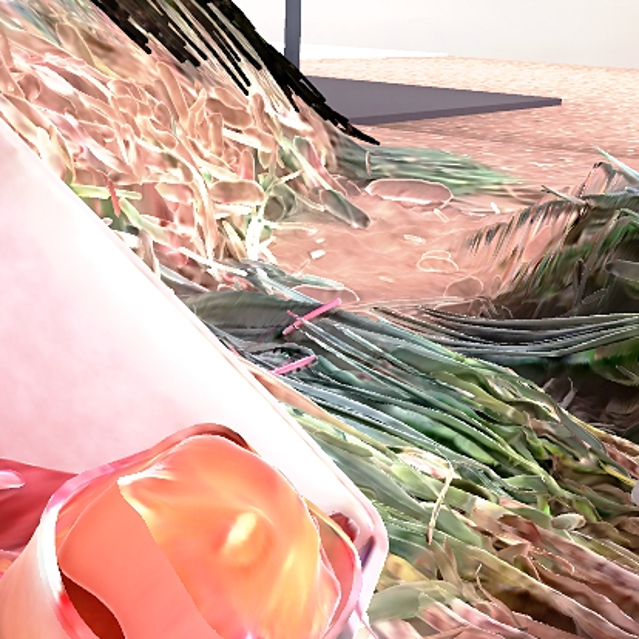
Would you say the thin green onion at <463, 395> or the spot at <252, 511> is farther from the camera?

The thin green onion at <463, 395>

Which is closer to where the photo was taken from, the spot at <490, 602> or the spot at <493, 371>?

The spot at <490, 602>

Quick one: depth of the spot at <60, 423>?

0.769 m

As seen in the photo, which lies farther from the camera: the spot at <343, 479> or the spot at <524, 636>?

The spot at <524, 636>

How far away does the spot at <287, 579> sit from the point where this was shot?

0.535 m

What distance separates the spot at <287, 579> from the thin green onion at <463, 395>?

0.831 m

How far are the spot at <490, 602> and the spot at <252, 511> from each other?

0.434 m

